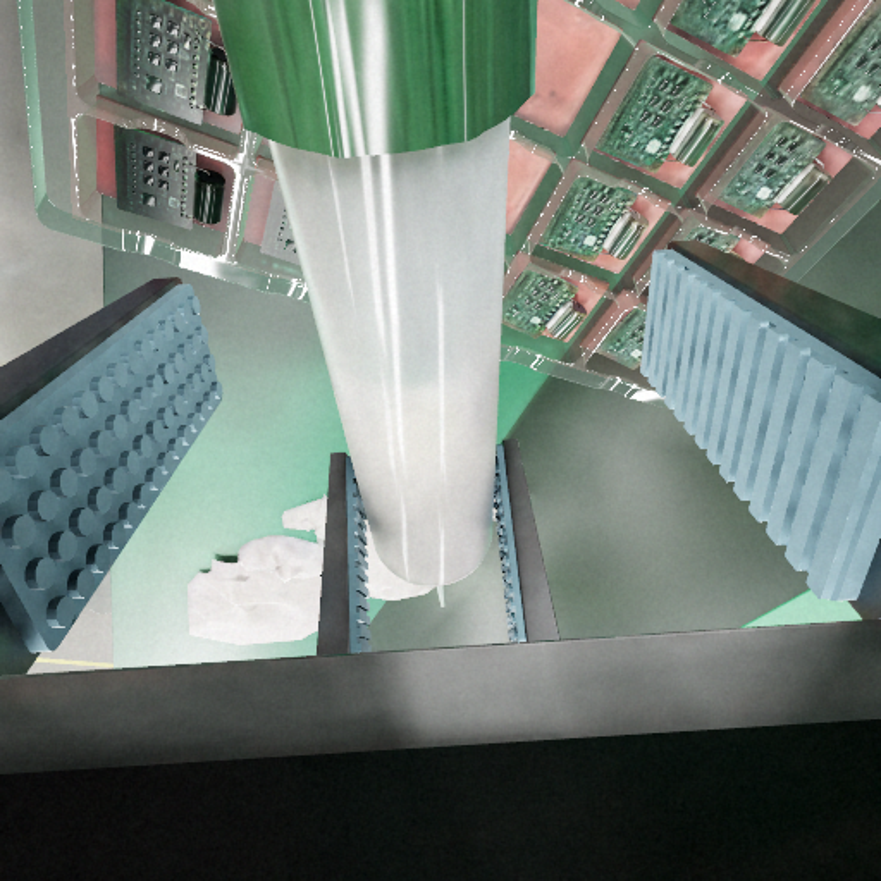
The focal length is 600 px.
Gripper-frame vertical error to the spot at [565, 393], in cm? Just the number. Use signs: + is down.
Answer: +18.8
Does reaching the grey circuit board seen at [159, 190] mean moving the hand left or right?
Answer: left
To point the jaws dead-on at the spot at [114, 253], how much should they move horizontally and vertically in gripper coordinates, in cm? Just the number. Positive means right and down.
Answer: -20.5, +5.5
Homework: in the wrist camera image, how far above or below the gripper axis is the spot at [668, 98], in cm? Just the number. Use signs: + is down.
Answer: -3.4
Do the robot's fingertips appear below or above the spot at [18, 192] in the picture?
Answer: below
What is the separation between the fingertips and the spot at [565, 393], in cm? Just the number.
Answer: 42.3
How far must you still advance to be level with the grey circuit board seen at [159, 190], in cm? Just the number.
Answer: 27.3
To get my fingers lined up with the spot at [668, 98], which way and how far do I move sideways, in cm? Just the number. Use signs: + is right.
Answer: +13.4
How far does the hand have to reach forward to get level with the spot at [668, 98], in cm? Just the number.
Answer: 26.5
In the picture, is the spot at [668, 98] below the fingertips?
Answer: no
